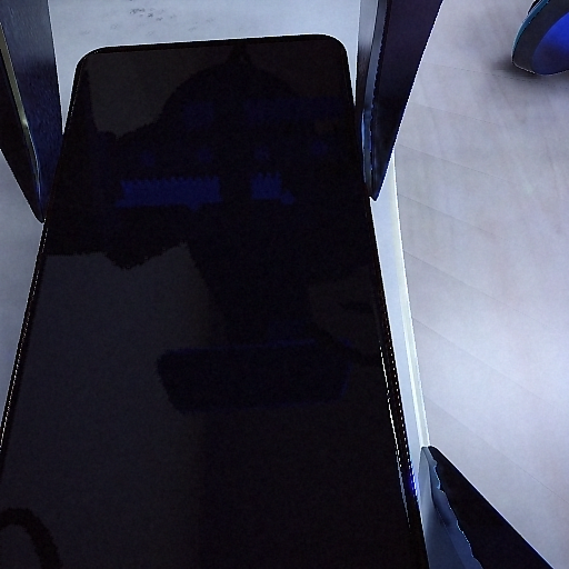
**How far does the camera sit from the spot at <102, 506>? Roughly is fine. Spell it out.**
ten centimetres

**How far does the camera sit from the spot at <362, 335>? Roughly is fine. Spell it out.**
eleven centimetres

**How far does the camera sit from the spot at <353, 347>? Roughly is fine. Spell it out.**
eleven centimetres

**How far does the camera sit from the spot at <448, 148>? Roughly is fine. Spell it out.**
thirty-one centimetres

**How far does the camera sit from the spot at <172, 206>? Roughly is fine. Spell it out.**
thirteen centimetres

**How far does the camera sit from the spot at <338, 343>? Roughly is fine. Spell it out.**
eleven centimetres

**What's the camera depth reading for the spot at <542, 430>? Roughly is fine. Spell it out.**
twenty-three centimetres

